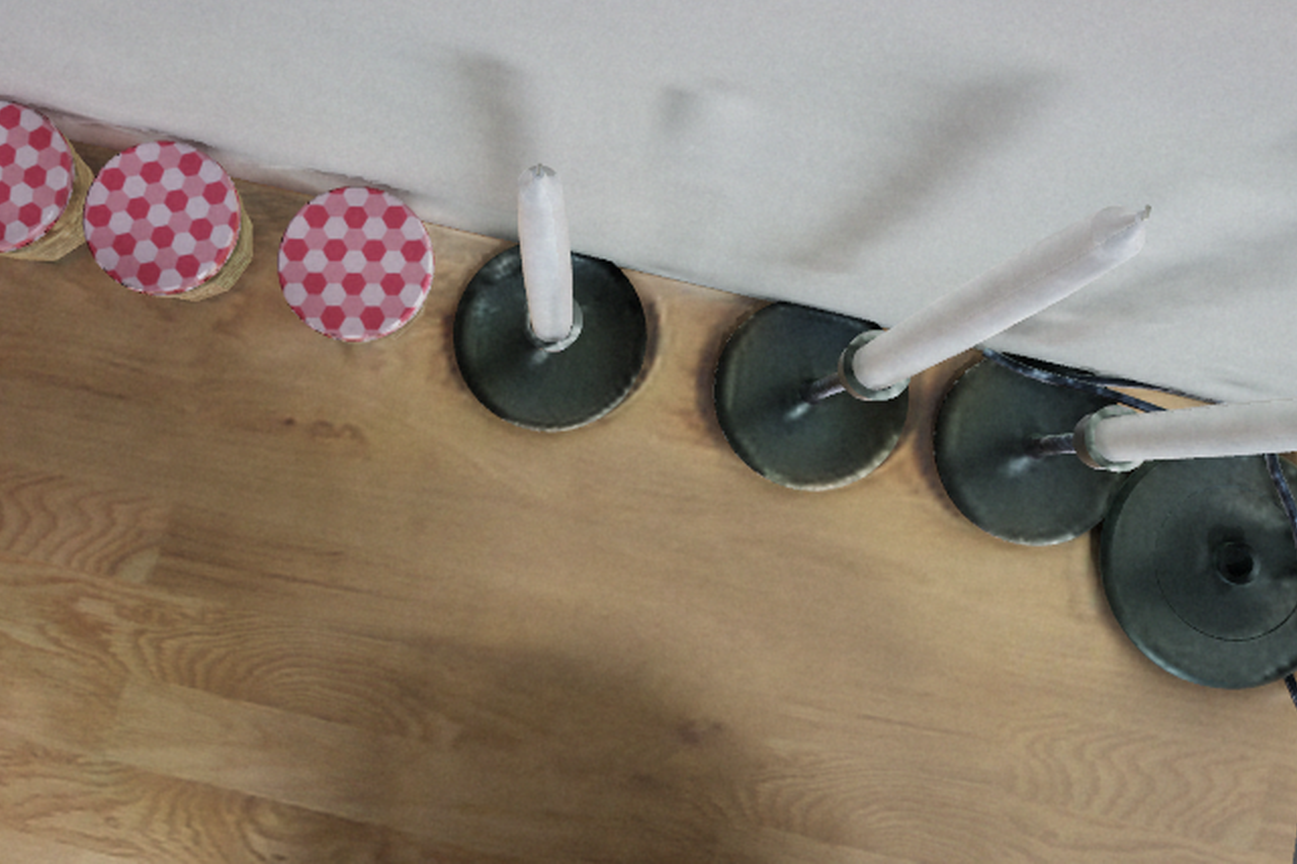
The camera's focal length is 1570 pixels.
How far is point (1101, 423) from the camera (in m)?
0.80
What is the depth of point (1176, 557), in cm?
92.0
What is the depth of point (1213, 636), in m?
0.91
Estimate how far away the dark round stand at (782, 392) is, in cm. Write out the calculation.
Actual size ≈ 11.7 cm
Opposite edges: (714, 377), (904, 421)
Size in the image = sqrt((904 - 714)^2 + (421 - 377)^2) = 195 px
Depth = focal length * actual size / size in the image = 1570 * 11.7 / 195 = 94.2 cm
